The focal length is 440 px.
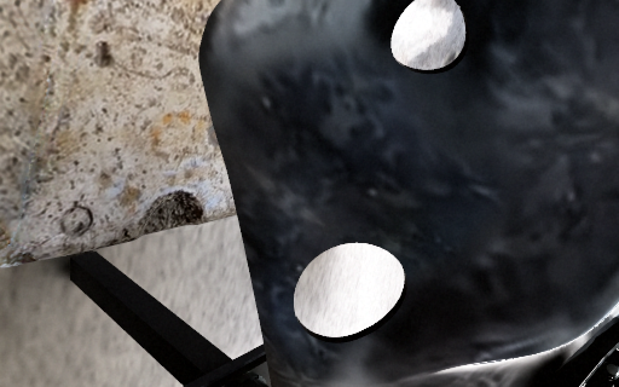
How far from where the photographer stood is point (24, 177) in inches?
11.26

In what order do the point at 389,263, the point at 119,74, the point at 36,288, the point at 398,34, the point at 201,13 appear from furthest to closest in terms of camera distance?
the point at 389,263
the point at 398,34
the point at 36,288
the point at 201,13
the point at 119,74

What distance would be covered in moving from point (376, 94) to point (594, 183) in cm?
6.7

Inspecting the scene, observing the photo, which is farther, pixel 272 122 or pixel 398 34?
pixel 398 34

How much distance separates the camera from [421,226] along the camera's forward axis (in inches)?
5.40

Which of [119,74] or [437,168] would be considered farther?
[119,74]

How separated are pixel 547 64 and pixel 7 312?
2.643ft

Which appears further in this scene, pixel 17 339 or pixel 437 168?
pixel 17 339

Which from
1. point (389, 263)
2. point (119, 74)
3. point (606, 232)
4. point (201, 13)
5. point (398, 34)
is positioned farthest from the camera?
point (389, 263)

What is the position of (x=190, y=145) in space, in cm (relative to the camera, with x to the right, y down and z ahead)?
(-10.2, -4.1, 37.7)

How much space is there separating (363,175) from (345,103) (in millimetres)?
23

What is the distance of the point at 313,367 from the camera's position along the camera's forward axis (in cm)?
15.9

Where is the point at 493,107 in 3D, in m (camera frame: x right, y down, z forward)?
(0.052, -0.025, 0.126)

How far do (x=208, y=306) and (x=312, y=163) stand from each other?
960mm

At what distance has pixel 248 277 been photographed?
3.626ft

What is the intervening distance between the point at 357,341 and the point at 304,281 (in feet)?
3.828

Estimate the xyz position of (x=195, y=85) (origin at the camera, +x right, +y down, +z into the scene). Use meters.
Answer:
(-0.094, -0.089, 0.363)

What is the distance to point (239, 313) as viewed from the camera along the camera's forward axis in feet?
3.685

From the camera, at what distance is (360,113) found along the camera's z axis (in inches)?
5.26

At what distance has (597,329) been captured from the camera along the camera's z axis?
0.157 m

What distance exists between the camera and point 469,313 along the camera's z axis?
0.471 feet

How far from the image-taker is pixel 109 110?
0.315 meters

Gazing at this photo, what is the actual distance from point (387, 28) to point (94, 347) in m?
0.878
